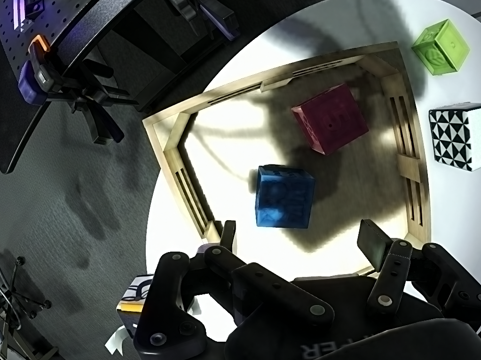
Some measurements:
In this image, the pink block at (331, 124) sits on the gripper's right.
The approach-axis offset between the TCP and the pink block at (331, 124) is 7 cm.
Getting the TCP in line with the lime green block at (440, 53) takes 21 cm right and 18 cm up.
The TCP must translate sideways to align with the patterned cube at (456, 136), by 23 cm right.
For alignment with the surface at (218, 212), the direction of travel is left.
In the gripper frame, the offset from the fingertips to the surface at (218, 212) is 7 cm left, 4 cm down and 12 cm forward.
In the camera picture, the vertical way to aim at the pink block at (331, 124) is up.
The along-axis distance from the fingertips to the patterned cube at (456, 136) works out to 7 cm.
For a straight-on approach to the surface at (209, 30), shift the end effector 11 cm left and 26 cm up.
